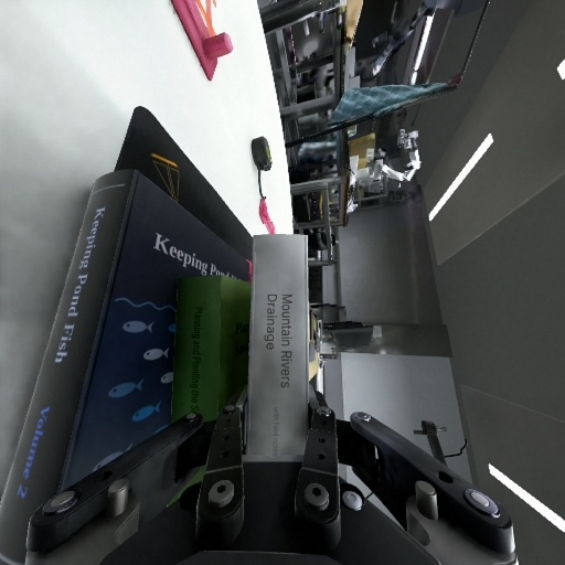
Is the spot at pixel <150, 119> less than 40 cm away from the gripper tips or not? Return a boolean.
true
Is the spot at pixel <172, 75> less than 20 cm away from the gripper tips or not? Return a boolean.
false
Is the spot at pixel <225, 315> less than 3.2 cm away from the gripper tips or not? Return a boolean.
false
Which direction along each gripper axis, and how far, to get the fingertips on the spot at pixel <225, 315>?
left by 4.6 cm, up by 6.1 cm, forward by 1.3 cm
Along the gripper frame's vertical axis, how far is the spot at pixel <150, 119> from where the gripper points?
up by 27.0 cm
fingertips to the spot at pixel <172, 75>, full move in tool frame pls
left by 13.6 cm, up by 36.0 cm, forward by 6.0 cm
